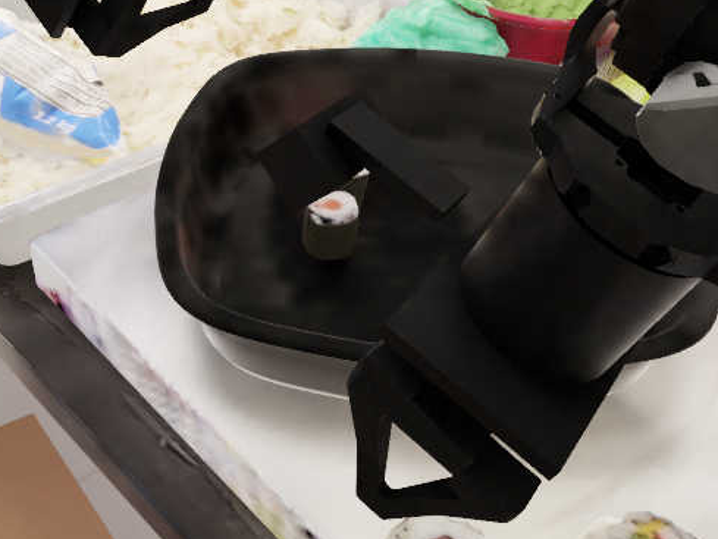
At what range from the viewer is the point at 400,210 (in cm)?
62.4

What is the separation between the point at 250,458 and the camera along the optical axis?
1.528 feet

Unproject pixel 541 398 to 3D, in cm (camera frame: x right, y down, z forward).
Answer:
(5.4, 3.9, 29.1)

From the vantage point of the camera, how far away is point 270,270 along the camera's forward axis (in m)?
0.569

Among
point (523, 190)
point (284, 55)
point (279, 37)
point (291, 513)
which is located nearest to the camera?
point (523, 190)

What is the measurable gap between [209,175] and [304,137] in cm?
31.5

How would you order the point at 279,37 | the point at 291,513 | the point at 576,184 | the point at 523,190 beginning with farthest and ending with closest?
the point at 279,37 > the point at 291,513 > the point at 523,190 > the point at 576,184

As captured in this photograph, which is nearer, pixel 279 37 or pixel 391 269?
pixel 391 269

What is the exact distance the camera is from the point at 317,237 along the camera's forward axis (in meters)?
0.566

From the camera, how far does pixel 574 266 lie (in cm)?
26.7

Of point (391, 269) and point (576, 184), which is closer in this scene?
point (576, 184)

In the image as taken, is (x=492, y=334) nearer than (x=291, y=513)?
Yes

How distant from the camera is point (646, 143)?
234mm

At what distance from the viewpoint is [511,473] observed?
306 millimetres

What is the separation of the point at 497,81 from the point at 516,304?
1.380ft

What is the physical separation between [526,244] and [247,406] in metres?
0.251

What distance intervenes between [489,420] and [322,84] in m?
0.436

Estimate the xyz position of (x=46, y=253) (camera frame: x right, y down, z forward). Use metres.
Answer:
(-0.192, -0.010, 0.573)

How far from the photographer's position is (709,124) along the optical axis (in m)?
0.211

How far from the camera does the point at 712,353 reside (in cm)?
54.7

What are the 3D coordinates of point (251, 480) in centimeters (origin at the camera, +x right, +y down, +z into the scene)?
(-5.3, 10.4, 47.1)

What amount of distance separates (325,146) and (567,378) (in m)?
0.106

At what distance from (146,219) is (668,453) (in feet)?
1.104
